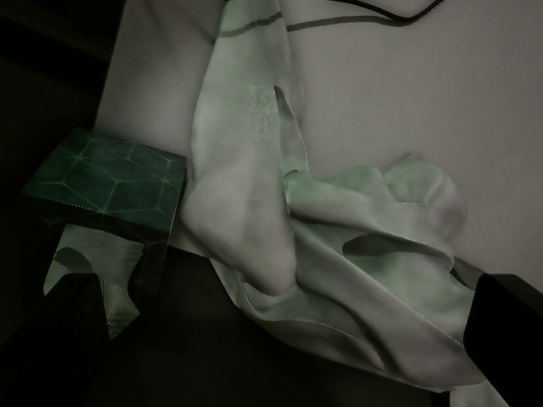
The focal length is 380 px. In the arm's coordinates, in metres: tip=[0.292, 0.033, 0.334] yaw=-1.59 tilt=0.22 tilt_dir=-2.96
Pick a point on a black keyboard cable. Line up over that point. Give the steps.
Black keyboard cable: pixel (421, 13)
Where the gripper would land: (239, 61)
Offset right in the image ≈ 0.155 m
Offset up in the image ≈ 0.033 m
Image right, in the arm's axes = (cos(yaw), sin(yaw)) = (cos(-1.59), sin(-1.59)) = (-0.019, -1.000)
Image up, in the arm's axes = (-sin(yaw), cos(yaw)) = (1.000, -0.019)
Move = offset right × image right + offset up × image up = 0.155 × (-0.019, -1.000) + 0.033 × (1.000, -0.019) = (0.030, -0.156) m
Target = tip + move = (0.292, 0.033) + (0.030, -0.156) = (0.322, -0.123) m
Distance to move = √(0.030² + (-0.156)²) = 0.159 m
Already lined up (within 0.02 m)? 0.159 ≥ 0.02, so no
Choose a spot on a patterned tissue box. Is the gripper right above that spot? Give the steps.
Patterned tissue box: pixel (75, 177)
Where the gripper would land: (239, 61)
Offset right in the image ≈ -0.131 m
Offset up in the image ≈ -0.070 m
Image right, in the arm's axes = (cos(yaw), sin(yaw)) = (cos(-1.59), sin(-1.59)) = (-0.019, -1.000)
Image up, in the arm's axes = (-sin(yaw), cos(yaw)) = (1.000, -0.019)
Move = offset right × image right + offset up × image up = -0.131 × (-0.019, -1.000) + (-0.070) × (1.000, -0.019) = (-0.068, 0.132) m
Target = tip + move = (0.292, 0.033) + (-0.068, 0.132) = (0.224, 0.165) m
Distance to move = √((-0.068)² + 0.132²) = 0.148 m
Lined up (within 0.02 m)? 0.148 ≥ 0.02, so no
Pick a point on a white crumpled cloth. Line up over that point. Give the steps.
White crumpled cloth: pixel (279, 265)
Where the gripper would land: (239, 61)
Offset right in the image ≈ 0.039 m
Offset up in the image ≈ -0.182 m
Image right, in the arm's axes = (cos(yaw), sin(yaw)) = (cos(-1.59), sin(-1.59)) = (-0.019, -1.000)
Image up, in the arm's axes = (-sin(yaw), cos(yaw)) = (1.000, -0.019)
Move = offset right × image right + offset up × image up = 0.039 × (-0.019, -1.000) + (-0.182) × (1.000, -0.019) = (-0.183, -0.036) m
Target = tip + move = (0.292, 0.033) + (-0.183, -0.036) = (0.109, -0.003) m
Distance to move = √((-0.183)² + (-0.036)²) = 0.187 m
Already lined up (within 0.02 m)? 0.187 ≥ 0.02, so no
